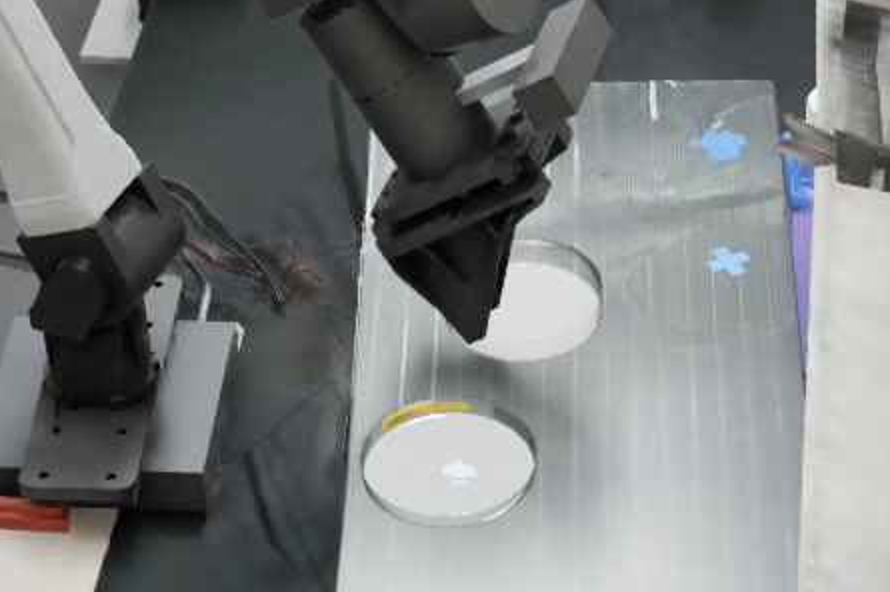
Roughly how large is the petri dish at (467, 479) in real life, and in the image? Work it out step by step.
Actual size ≈ 9.6 cm
Edge pixels: (358, 462), (537, 462)
Size in pixels = 537 - 358 = 179 px
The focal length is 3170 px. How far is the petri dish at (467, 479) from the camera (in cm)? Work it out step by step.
Distance from the camera = focal length * actual size / size in pixels = 3170 * 9.6 / 179 = 170.0 cm
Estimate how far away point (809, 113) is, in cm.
189.3
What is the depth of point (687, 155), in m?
1.907
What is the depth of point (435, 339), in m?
1.783
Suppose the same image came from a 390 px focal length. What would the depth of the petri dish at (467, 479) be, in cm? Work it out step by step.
Distance from the camera = focal length * actual size / size in pixels = 390 * 9.6 / 179 = 20.9 cm
